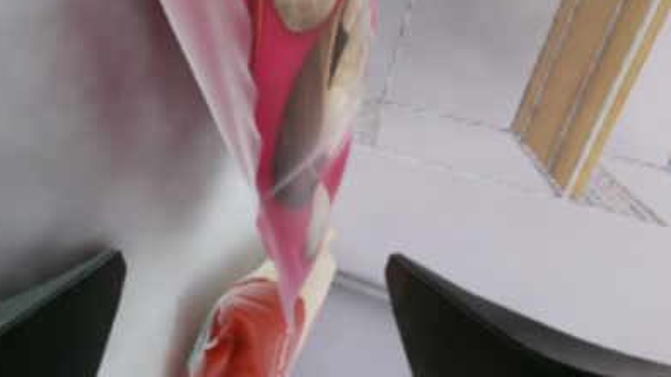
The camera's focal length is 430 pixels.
**Need depth of pixel (268,7) from the camera. Measure in cm.**
8.3 cm

**Depth estimate for pixel (227,86), please. Measure in cm.**
8.8 cm

**Between pixel (227,86) and pixel (593,359), how far is it (cm)?**
7.6 cm

**Where along the depth axis is pixel (593,359), counting from the camera (cm)?**
7.8 cm

**Give the depth of pixel (251,147) relative to the camera. Measure in cm.**
9.1 cm

**i need the depth for pixel (296,157)
Measure in cm.**
13.2 cm

**Verify: pixel (349,45) has smaller depth from the camera than pixel (562,96).**
yes

